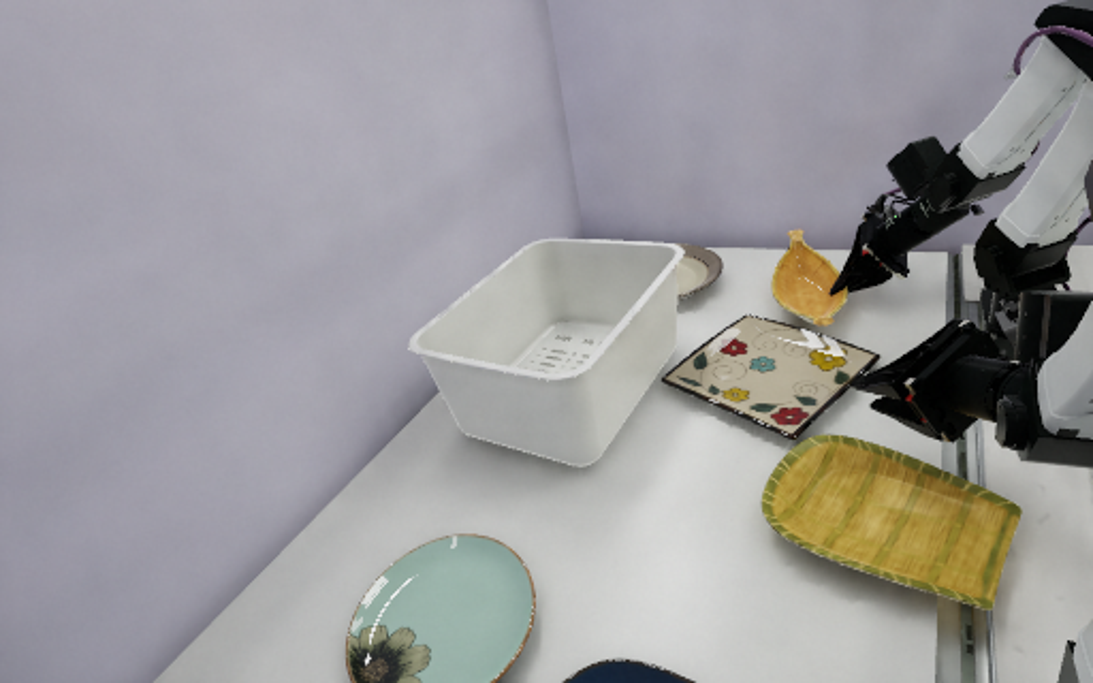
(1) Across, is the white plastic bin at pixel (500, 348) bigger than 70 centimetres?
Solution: Nope.
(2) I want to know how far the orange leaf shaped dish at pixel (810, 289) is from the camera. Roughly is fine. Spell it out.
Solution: One hundred one centimetres.
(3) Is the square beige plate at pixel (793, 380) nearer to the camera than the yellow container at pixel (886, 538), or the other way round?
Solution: The yellow container.
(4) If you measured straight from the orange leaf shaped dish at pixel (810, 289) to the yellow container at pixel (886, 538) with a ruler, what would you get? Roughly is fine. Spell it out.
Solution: Fifty-one centimetres.
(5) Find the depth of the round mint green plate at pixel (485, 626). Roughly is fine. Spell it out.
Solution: Sixty-one centimetres.
